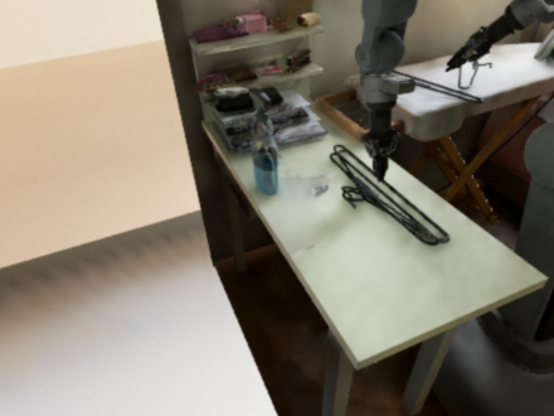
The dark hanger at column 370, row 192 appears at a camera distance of 0.9 metres.
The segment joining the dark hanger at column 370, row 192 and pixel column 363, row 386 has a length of 0.8 metres.
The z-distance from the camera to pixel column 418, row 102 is 1.2 metres.
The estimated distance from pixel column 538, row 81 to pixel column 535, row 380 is 0.9 metres.
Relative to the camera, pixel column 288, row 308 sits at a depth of 1.6 metres.
